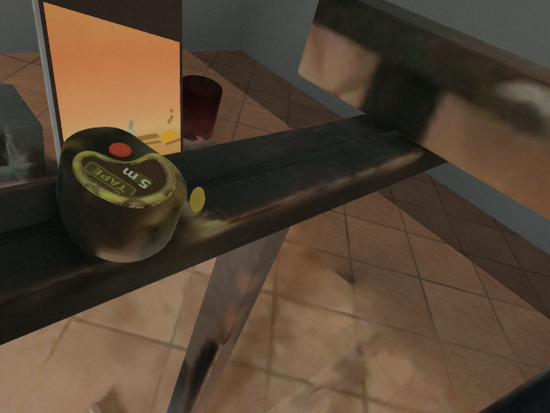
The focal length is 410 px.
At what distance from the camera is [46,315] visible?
6.89 inches

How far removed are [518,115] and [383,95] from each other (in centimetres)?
10.6

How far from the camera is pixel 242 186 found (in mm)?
261

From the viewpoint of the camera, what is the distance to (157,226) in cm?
17.3

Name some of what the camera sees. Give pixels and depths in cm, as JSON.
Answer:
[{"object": "rectangular beam", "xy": [484, 118], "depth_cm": 34.2}, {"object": "tape measure", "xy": [147, 190], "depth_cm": 17.6}]

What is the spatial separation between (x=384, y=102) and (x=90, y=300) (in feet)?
1.006

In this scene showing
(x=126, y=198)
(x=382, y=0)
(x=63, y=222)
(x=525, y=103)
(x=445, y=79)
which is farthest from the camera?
(x=382, y=0)

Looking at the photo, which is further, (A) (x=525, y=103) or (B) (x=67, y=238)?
(A) (x=525, y=103)

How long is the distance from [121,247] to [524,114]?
11.89 inches

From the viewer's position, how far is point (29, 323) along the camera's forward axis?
171 millimetres

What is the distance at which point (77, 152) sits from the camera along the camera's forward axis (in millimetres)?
182

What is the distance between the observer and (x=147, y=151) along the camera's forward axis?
200 mm

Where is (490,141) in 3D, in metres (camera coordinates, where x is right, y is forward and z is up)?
(0.166, 0.345, 0.050)

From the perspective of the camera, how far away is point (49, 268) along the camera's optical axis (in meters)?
0.169

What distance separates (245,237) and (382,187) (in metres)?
0.168

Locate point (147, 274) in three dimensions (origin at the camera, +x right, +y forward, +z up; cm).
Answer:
(-6.9, 21.1, -3.6)

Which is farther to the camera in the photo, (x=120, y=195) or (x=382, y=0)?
(x=382, y=0)

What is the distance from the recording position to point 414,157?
382mm
